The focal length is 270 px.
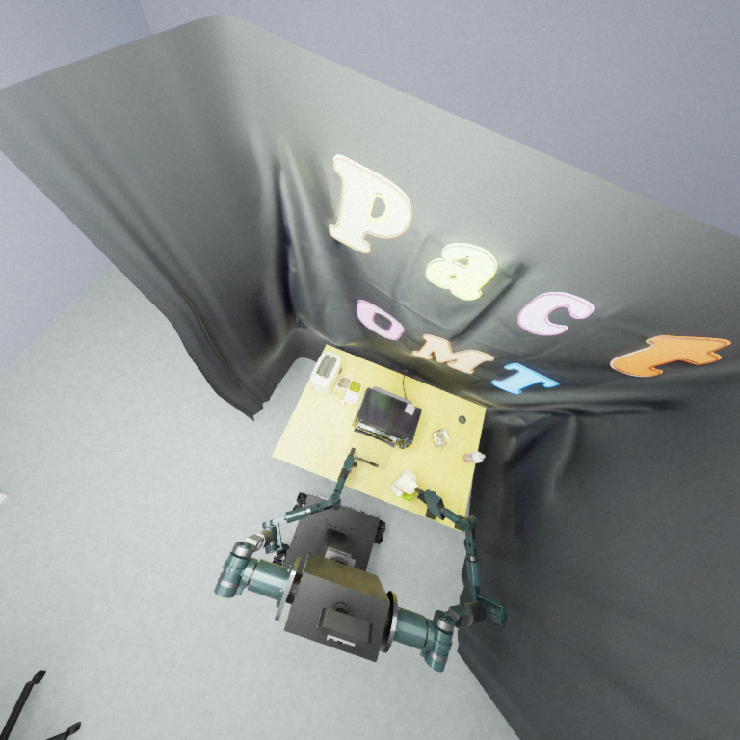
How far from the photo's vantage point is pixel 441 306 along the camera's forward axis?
45.73 inches

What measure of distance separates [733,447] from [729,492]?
0.155 meters

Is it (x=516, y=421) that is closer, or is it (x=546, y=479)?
(x=546, y=479)

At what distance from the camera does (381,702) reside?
1.821m

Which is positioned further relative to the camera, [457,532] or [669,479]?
[457,532]

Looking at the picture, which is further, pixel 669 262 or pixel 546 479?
pixel 546 479

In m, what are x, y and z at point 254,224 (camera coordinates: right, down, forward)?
(-0.464, -0.584, 1.094)

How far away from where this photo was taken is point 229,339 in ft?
4.485

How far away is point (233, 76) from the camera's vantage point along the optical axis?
725 mm

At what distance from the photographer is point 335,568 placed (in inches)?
42.40

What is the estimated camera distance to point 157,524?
6.553 feet

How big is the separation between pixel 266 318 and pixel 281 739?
2.598 metres

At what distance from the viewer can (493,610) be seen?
115.6 centimetres

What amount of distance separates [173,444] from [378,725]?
2.417 m

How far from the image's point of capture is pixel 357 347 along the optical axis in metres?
1.909

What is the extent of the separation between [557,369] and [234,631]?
8.471 feet

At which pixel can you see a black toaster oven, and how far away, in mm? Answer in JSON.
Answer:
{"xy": [376, 450], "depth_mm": 1650}

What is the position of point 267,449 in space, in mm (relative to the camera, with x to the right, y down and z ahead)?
(-864, 669, 2287)
